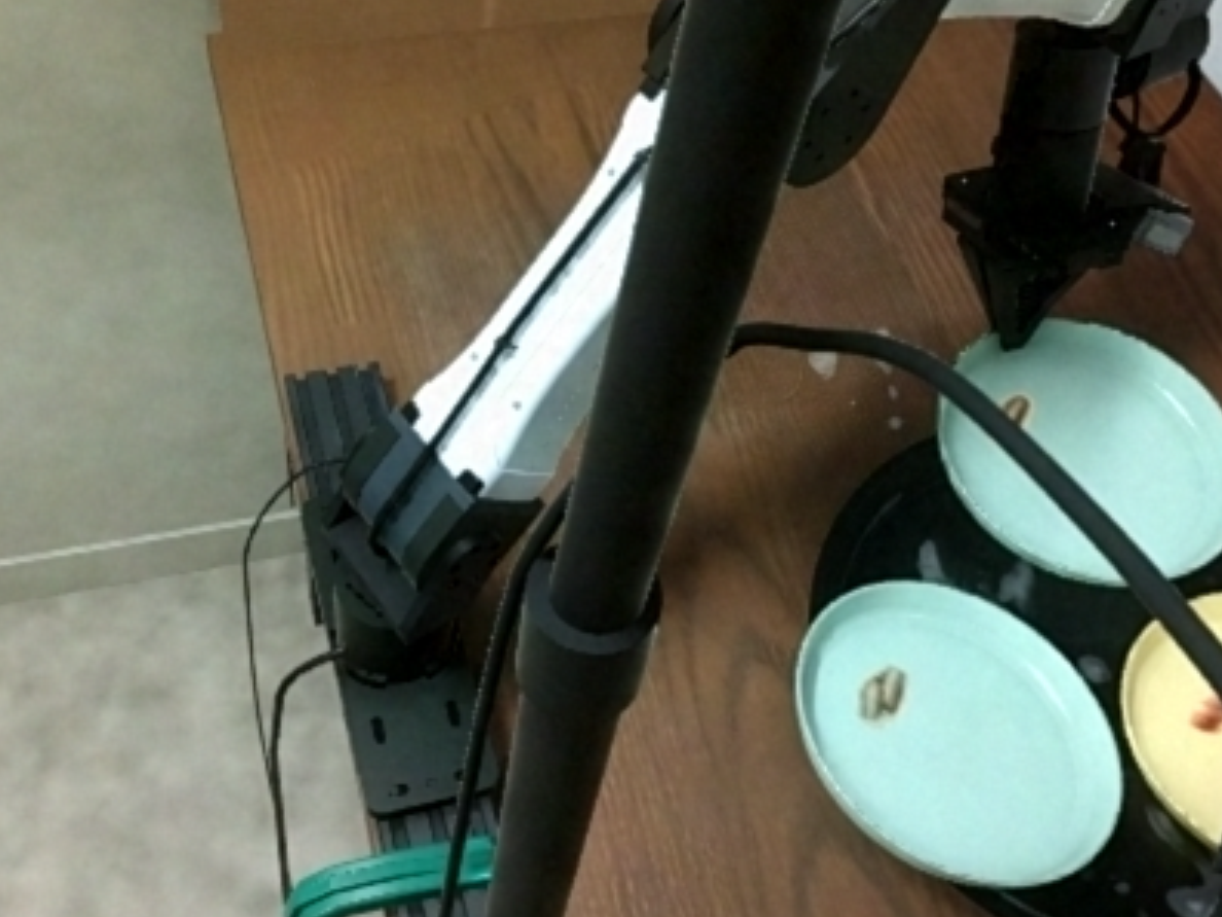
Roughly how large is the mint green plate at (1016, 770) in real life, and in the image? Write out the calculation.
Physical size ≈ 18.5 cm
Edges: (827, 608), (1082, 864)
Size in pixels = √((1082 - 827)² + (864 - 608)²) = 361 px
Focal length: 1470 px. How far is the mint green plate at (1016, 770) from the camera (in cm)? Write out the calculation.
Distance from the camera = focal length · physical size / size in pixels = 1470 · 18.5 / 361 = 75.3 cm
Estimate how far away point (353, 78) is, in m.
1.136
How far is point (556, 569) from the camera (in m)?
0.306
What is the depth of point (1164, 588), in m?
0.183
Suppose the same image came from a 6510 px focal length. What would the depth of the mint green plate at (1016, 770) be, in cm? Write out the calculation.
Distance from the camera = focal length · physical size / size in pixels = 6510 · 18.5 / 361 = 333.6 cm
